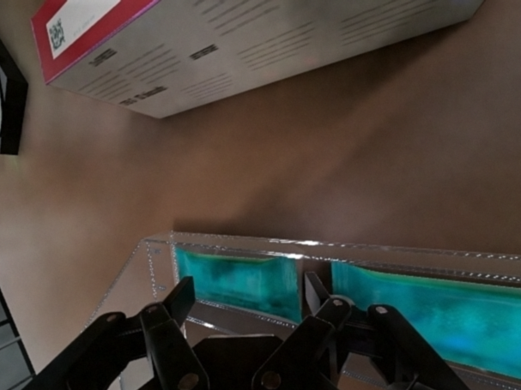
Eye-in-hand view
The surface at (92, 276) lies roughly 12.8 inches from the fingertips.
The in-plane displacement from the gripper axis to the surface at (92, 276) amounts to 11.0 inches to the left and 3.0 inches down.
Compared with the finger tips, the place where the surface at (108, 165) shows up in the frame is higher.
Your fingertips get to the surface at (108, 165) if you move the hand 7.8 inches to the left, 4.2 inches up and 4.0 inches forward.
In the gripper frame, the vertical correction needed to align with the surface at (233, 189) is 3.0 inches up.
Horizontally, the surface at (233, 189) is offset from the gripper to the left.
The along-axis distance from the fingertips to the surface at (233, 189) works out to 0.8 inches.
